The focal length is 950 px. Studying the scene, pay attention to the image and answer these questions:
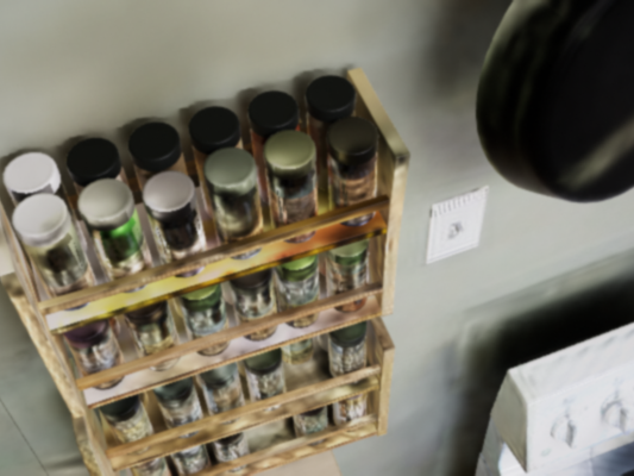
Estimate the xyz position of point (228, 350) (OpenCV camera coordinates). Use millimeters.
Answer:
(-84, 107, 900)

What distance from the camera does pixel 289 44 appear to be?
2.492ft

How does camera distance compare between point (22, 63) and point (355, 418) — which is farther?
point (355, 418)

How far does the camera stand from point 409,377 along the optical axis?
1.34 metres

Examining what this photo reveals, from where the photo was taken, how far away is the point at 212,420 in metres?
0.98

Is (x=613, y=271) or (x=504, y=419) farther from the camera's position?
(x=613, y=271)

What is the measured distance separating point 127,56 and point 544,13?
30.3 cm

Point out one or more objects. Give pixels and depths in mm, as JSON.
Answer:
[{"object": "spice jar", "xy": [233, 179], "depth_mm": 714}]

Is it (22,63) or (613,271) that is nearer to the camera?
(22,63)

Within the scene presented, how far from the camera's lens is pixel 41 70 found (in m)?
0.69

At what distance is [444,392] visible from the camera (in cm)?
143.2

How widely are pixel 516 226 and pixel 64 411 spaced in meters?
0.56

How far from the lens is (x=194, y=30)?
0.71 metres

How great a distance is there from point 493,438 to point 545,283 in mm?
223

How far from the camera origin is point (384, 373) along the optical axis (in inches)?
40.06

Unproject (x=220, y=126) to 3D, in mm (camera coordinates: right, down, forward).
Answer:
(-75, -87, 740)

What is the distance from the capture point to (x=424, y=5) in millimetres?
783

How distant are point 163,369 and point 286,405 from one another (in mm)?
194
